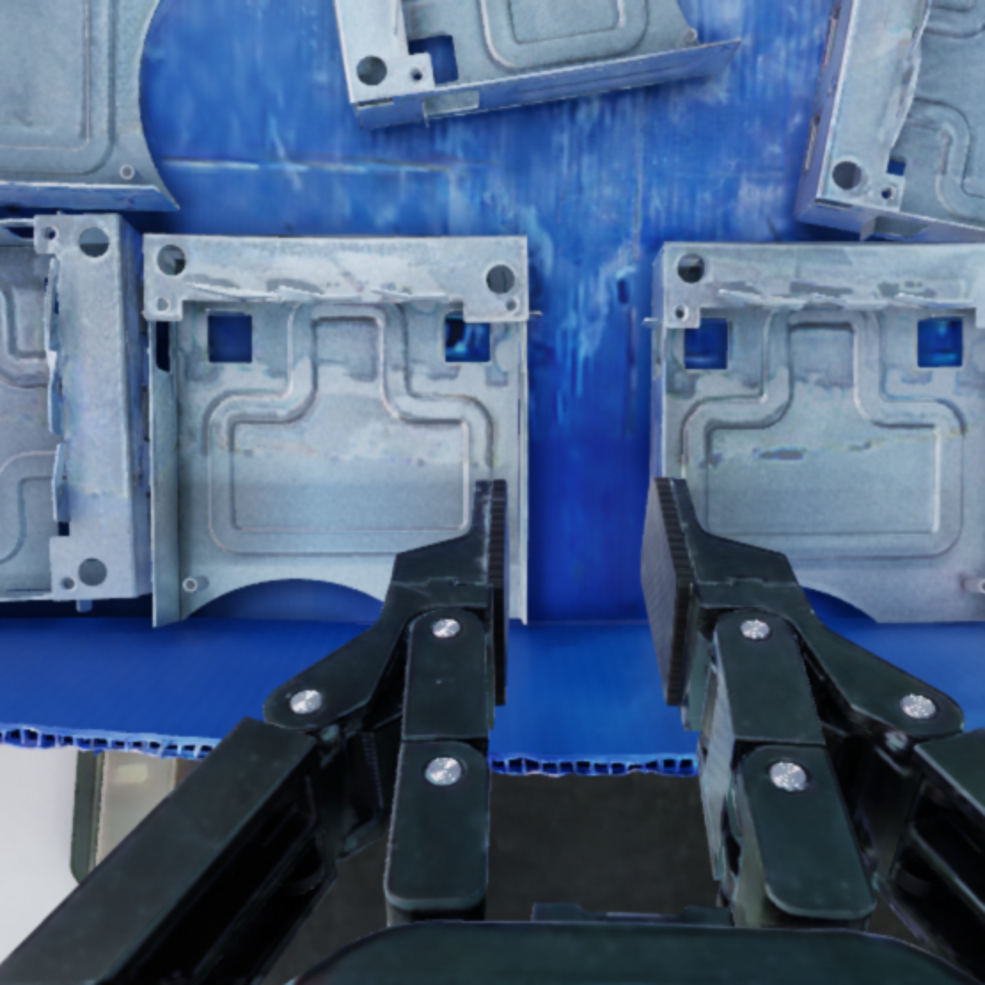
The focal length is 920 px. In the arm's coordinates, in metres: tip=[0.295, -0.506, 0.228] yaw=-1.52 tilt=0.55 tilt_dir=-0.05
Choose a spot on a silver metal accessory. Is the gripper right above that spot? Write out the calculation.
Silver metal accessory: pixel (856, 510)
Where the gripper would land: (526, 540)
Gap right in the picture ≈ 0.104 m
Gap up in the picture ≈ 0.011 m
Picture right, in the arm's axes = (cos(yaw), sin(yaw)) = (cos(-1.52), sin(-1.52)) = (0.051, -0.999)
Picture up, in the arm's axes = (-sin(yaw), cos(yaw)) = (0.999, 0.051)
Move = gap right · picture right + gap up · picture up = 0.104 · (0.051, -0.999) + 0.011 · (0.999, 0.051) = (0.016, -0.103) m
Target = tip + move = (0.295, -0.506) + (0.016, -0.103) = (0.311, -0.609) m
Distance to move = √(0.016² + (-0.103)²) = 0.104 m
Lined up (within 0.02 m)? 0.104 ≥ 0.02, so no
